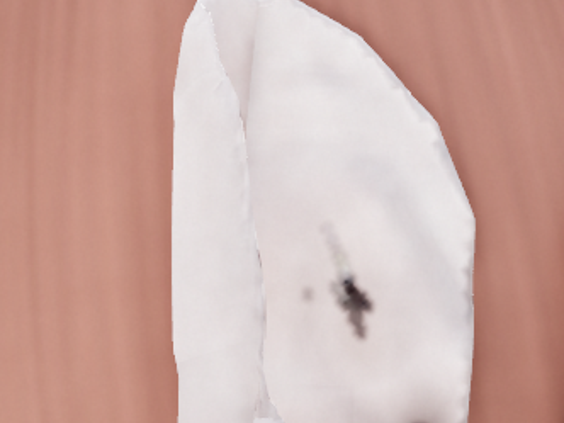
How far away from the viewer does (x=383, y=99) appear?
0.29 m

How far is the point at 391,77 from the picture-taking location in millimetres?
299

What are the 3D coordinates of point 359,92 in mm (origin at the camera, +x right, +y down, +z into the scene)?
(33, -53, 295)

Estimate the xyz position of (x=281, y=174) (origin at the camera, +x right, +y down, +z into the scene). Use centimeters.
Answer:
(0.0, -1.5, 28.1)

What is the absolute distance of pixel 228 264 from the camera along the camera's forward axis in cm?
18.6

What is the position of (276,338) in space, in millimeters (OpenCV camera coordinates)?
(-3, 49, 258)

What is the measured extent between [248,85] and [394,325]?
0.12m

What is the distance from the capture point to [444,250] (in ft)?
0.90

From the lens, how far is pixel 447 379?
254 millimetres

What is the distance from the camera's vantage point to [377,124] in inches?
11.47

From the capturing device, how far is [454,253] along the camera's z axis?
27.3 cm

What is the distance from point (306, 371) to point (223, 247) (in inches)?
3.37

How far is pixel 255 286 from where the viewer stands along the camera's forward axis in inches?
7.04

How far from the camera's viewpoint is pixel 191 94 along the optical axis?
0.737 ft
